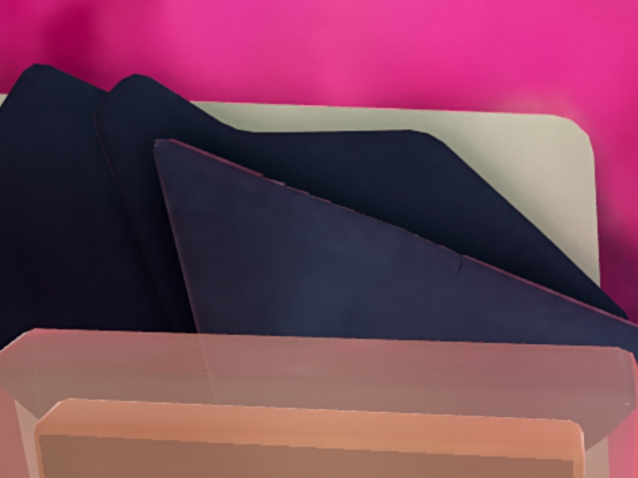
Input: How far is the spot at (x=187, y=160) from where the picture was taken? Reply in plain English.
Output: I'd estimate 10.4 centimetres.
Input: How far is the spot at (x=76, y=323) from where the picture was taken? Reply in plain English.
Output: I'd estimate 12.0 centimetres.
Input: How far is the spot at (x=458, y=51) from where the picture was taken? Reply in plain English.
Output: I'd estimate 11.0 centimetres.
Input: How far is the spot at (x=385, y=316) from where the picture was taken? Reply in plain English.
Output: I'd estimate 10.3 centimetres.
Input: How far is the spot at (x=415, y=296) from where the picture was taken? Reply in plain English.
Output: I'd estimate 10.2 centimetres.
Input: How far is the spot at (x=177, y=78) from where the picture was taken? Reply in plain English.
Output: I'd estimate 11.8 centimetres.
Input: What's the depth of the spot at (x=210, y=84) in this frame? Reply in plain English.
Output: 11.7 centimetres.
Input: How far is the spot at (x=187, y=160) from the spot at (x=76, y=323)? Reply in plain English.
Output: Approximately 2.8 centimetres.
